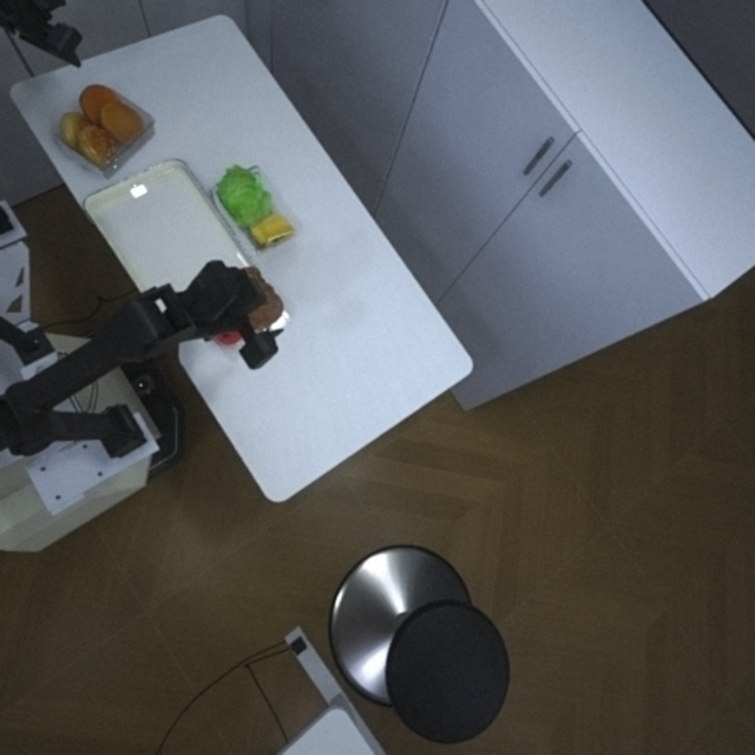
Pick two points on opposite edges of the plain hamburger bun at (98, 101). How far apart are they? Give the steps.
Actual span ≈ 9.2 cm
Edges: (87, 119), (108, 87)
Span in pixels = √((108 − 87)² + (119 − 87)²) = 38 px
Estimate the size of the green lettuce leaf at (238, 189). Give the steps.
Actual span ≈ 10.5 cm
Edges: (223, 177), (258, 206)
Span in pixels = √((258 − 223)² + (206 − 177)²) = 45 px
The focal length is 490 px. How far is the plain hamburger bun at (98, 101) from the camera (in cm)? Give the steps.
Distance = focal length × actual span / span in pixels = 490 × 9.2 / 38 = 118.6 cm
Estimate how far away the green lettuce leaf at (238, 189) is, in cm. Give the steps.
Distance = focal length × actual span / span in pixels = 490 × 10.5 / 45 = 114.3 cm
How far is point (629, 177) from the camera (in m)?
0.942
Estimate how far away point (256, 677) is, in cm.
171.9
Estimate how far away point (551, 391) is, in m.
2.204
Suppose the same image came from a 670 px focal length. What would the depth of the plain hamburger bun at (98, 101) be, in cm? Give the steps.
Distance = focal length × actual span / span in pixels = 670 × 9.2 / 38 = 162.2 cm
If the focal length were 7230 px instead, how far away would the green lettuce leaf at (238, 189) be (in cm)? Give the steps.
Distance = focal length × actual span / span in pixels = 7230 × 10.5 / 45 = 1687.0 cm
